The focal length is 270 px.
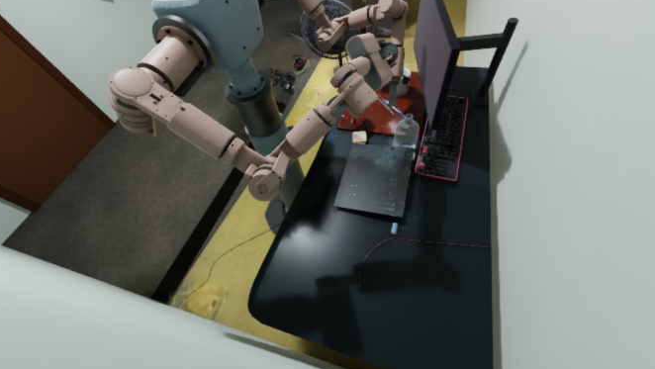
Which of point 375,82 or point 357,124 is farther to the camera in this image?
point 357,124

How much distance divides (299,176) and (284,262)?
2.041 feet

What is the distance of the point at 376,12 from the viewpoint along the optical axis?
3.290 feet

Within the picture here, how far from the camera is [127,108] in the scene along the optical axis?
1.868ft

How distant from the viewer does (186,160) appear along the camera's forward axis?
2.233 meters

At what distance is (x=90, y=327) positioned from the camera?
307 mm

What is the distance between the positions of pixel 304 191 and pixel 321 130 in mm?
464

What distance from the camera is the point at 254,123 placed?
3.544ft

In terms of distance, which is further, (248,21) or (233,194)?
(233,194)

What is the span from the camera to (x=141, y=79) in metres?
0.564

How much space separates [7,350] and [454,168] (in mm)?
1095

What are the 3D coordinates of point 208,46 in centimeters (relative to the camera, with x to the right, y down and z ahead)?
(-30.8, -35.8, 68.8)

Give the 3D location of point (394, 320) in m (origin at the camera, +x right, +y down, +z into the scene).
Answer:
(0.188, 0.384, 0.801)

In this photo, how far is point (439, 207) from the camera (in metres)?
0.965

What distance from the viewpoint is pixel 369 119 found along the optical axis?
120.7 cm

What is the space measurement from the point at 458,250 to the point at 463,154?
1.267ft

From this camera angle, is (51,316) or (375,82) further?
(375,82)

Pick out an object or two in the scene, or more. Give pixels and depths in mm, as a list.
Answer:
- flat black rectangular panel (362, 181): 1031 mm
- black keyboard (447, 135): 1100 mm
- clear plastic bottle (405, 129): 1007 mm
- computer monitor (437, 36): 889 mm
